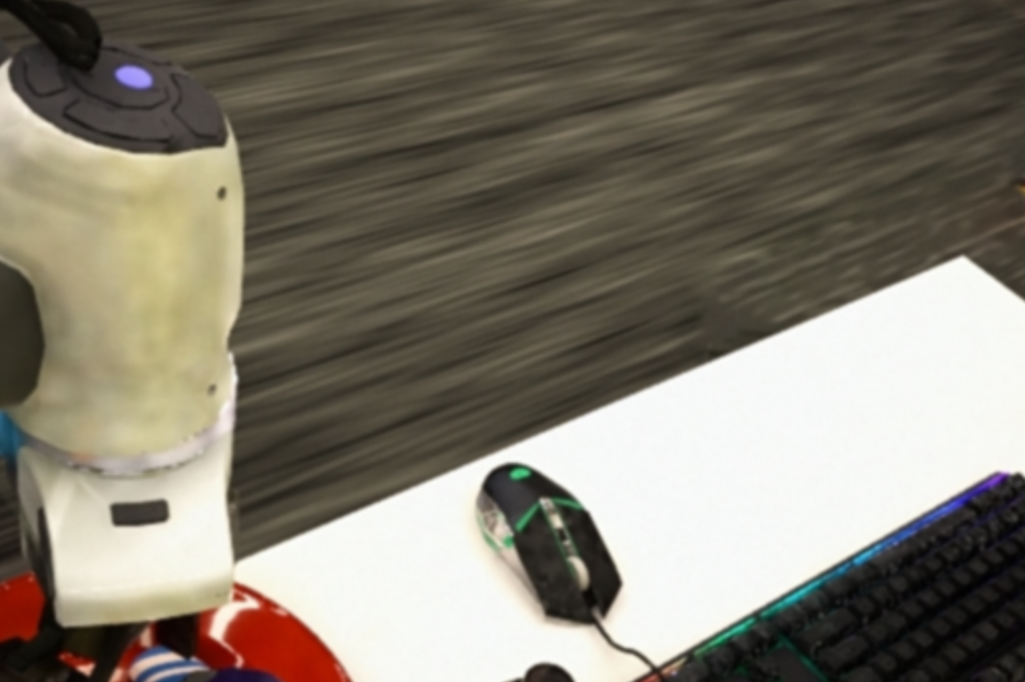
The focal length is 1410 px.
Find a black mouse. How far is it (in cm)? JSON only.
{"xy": [537, 535], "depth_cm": 87.5}
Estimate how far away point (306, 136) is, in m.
2.525
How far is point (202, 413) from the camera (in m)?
0.523
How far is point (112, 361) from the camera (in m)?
0.481
